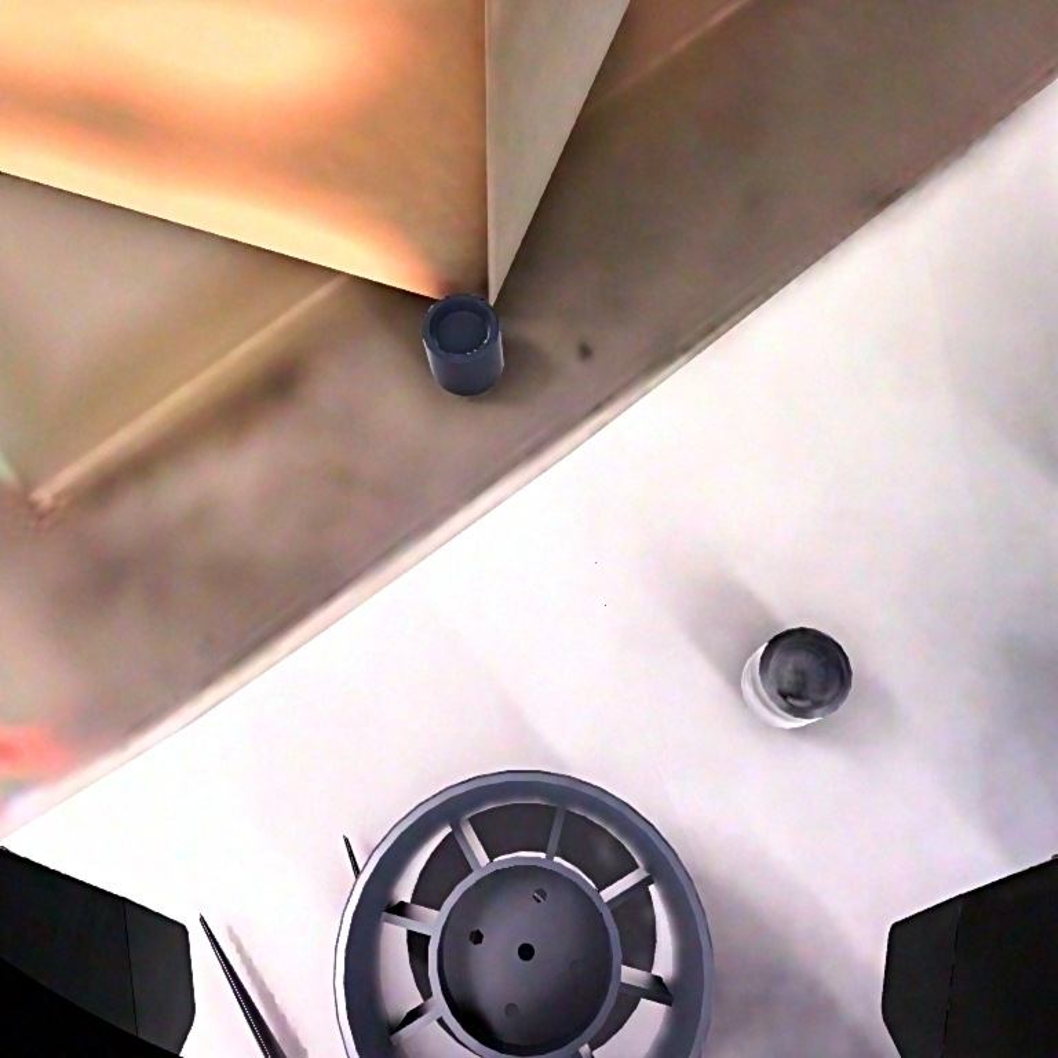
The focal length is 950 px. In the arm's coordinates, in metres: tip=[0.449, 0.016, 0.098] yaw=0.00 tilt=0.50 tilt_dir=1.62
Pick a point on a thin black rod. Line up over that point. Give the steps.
Thin black rod: pixel (247, 1002)
Going straight down, the gripper lands at: (543, 874)
Gap right in the image: about -0.056 m
Gap up in the image: about -0.025 m
Image right, in the arm's axes = (cos(yaw), sin(yaw)) = (cos(0.00), sin(0.00)) = (1.000, 0.000)
Image up, in the arm's axes = (-sin(yaw), cos(yaw)) = (0.000, 1.000)
Move = gap right * image right + gap up * image up = -0.056 * (1.000, 0.000) + (-0.025) * (0.000, 1.000) = (-0.056, -0.025) m
New position = tip + move = (0.449, 0.016) + (-0.056, -0.025) = (0.393, -0.009) m
Length of the move = sqrt((-0.056)^2 + (-0.025)^2) = 0.061 m
Lined up already (within 0.02 m)? 0.061 >= 0.02, so no
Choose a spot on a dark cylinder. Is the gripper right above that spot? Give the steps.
Dark cylinder: pixel (821, 681)
Going straight down, the gripper lands at: (543, 874)
Gap right in the image: about 0.055 m
Gap up in the image: about 0.035 m
Image right, in the arm's axes = (cos(yaw), sin(yaw)) = (cos(0.00), sin(0.00)) = (1.000, 0.000)
Image up, in the arm's axes = (-sin(yaw), cos(yaw)) = (0.000, 1.000)
Move = gap right * image right + gap up * image up = 0.055 * (1.000, 0.000) + 0.035 * (0.000, 1.000) = (0.055, 0.035) m
New position = tip + move = (0.449, 0.016) + (0.055, 0.035) = (0.504, 0.051) m
Length of the move = sqrt(0.055^2 + 0.035^2) = 0.065 m
Lined up (within 0.02 m)? 0.065 >= 0.02, so no
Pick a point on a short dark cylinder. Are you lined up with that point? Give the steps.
Short dark cylinder: pixel (467, 364)
Going straight down, the gripper lands at: (543, 874)
Gap right in the image: about -0.016 m
Gap up in the image: about 0.103 m
Image right, in the arm's axes = (cos(yaw), sin(yaw)) = (cos(0.00), sin(0.00)) = (1.000, 0.000)
Image up, in the arm's axes = (-sin(yaw), cos(yaw)) = (0.000, 1.000)
Move = gap right * image right + gap up * image up = -0.016 * (1.000, 0.000) + 0.103 * (0.000, 1.000) = (-0.016, 0.103) m
New position = tip + move = (0.449, 0.016) + (-0.016, 0.103) = (0.433, 0.119) m
Length of the move = sqrt((-0.016)^2 + 0.103^2) = 0.104 m
Lined up (within 0.02 m)? 0.104 >= 0.02, so no
